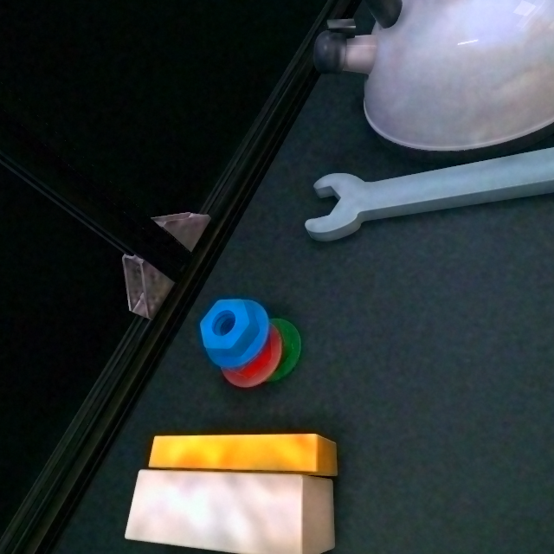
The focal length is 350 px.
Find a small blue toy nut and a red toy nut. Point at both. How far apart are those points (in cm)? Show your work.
Small blue toy nut: at (249, 316), depth ≈ 15.5 cm
Red toy nut: at (271, 357), depth ≈ 16.4 cm
Gap across the image ≈ 2.2 cm
Depth gap = 16.4 - 15.5 = 0.9 cm
Straight-line distance = √(gap across the image² + depth gap²) = √(2.2² + 0.9²) = 2.4 cm
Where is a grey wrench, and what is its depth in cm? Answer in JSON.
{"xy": [456, 193], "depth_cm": 17.4}
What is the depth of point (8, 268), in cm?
16.1
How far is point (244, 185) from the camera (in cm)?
24.4
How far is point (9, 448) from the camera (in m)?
0.17
